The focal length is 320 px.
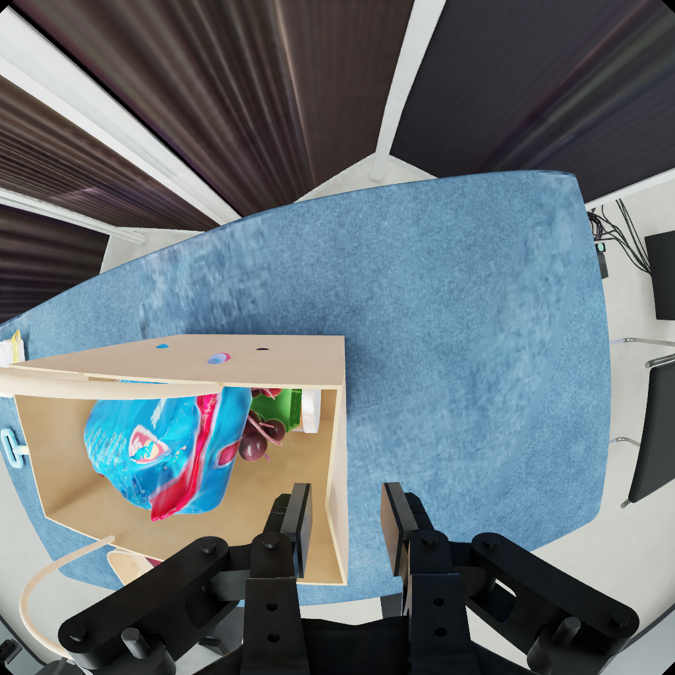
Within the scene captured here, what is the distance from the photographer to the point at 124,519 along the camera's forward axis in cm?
15.4

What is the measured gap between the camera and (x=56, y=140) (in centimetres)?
25.9

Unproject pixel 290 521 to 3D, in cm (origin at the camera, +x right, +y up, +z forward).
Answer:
(-1.6, -6.1, 9.5)

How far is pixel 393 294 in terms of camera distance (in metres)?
0.378

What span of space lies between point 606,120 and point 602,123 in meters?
0.012

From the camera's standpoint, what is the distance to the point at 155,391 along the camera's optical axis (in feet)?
0.223

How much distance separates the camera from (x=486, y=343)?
1.250 ft

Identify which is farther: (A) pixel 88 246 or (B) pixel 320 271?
(A) pixel 88 246

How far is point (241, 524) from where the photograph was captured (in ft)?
0.568

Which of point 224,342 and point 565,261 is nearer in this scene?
point 224,342

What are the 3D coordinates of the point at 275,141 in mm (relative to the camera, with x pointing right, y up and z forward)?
(-118, 372, 526)

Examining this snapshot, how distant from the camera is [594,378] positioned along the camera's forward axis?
15.10 inches

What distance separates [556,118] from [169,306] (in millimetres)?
715

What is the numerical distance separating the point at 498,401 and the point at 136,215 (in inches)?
36.60

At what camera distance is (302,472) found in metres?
0.249

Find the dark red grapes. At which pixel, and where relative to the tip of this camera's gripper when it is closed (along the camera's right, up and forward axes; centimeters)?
(260,438), offset (-5.3, 0.8, 7.2)

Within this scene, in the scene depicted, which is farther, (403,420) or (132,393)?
(403,420)

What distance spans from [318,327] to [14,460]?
0.717 meters
